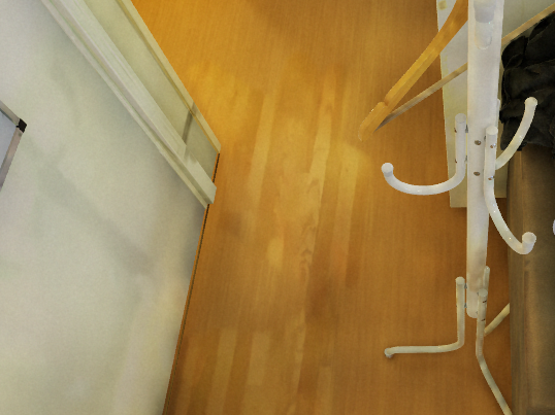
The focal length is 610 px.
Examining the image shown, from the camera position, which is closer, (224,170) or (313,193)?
(313,193)

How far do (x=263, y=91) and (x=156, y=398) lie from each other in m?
1.248

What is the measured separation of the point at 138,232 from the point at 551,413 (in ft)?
4.028

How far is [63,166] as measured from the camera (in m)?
1.515

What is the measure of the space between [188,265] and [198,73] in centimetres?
91.2

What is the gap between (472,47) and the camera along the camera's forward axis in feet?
2.334

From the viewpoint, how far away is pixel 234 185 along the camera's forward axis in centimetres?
229.8

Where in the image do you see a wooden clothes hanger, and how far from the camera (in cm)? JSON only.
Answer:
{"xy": [433, 50], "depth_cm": 78.1}

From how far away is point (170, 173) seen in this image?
2034mm

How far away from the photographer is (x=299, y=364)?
6.216 ft

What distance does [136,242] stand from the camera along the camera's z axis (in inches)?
71.77

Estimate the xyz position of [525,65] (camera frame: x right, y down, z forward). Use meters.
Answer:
(0.515, -0.296, 1.252)

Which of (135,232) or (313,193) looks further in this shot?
(313,193)

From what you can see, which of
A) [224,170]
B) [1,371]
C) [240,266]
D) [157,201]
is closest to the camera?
[1,371]

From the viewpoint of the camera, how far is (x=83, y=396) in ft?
5.124

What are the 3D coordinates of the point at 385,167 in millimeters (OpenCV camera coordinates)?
(173, -64, 973)

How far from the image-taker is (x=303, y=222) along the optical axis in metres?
2.138

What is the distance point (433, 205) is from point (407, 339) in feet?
1.545
